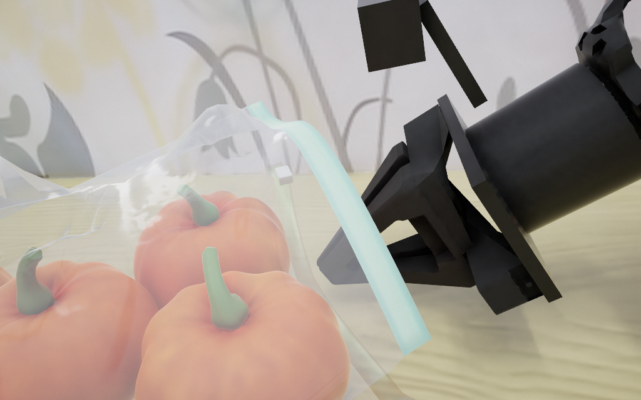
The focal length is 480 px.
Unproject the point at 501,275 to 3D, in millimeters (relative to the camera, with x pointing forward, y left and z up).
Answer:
(196, -74, -31)

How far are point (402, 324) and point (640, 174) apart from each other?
0.123m

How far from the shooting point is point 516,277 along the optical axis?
7.76 inches

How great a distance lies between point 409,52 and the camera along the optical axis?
0.180 metres

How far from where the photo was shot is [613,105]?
0.599 feet

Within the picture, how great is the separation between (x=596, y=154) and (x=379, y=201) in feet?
0.299

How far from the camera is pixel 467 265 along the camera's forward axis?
0.225 metres

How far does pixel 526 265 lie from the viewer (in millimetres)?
188

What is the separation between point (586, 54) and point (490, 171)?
0.062 meters

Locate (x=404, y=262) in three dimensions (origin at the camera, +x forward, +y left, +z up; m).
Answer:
(0.249, -0.044, -0.032)

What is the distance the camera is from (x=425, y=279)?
0.790 feet

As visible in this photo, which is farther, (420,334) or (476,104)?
(476,104)

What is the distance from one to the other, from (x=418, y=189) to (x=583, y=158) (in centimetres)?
6.5

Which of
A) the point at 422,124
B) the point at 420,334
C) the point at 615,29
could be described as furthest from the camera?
the point at 422,124

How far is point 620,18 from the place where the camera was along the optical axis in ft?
0.620

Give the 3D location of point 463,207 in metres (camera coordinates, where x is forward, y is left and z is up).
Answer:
(0.250, -0.075, -0.004)

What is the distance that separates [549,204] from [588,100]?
0.144ft

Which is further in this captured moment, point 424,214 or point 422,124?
point 422,124

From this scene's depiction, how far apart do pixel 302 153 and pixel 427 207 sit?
6.7 cm

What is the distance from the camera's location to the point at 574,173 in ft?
0.628

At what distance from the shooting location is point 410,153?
23.1 cm

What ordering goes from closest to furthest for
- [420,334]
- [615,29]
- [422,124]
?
[420,334], [615,29], [422,124]

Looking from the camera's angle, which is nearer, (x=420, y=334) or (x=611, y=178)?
(x=420, y=334)
